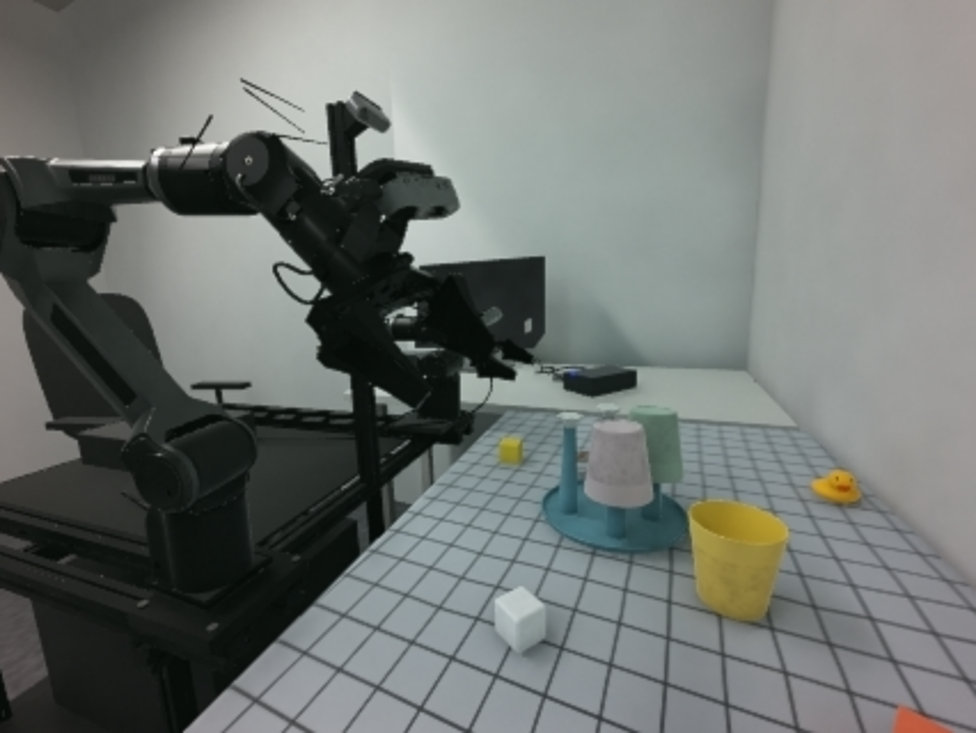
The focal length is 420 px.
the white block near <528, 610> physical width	5 cm
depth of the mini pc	119 cm
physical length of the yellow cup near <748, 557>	10 cm
